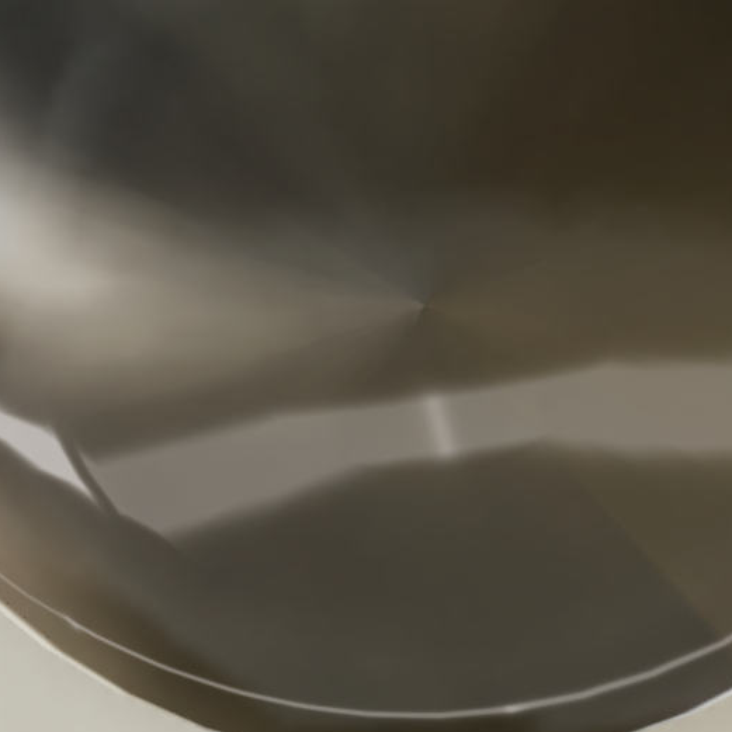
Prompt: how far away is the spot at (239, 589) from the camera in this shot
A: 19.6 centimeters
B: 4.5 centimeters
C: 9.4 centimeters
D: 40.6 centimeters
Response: C

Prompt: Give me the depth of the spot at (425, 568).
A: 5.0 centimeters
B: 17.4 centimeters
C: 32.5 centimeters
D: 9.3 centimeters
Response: D

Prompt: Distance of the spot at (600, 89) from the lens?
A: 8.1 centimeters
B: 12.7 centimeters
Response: A

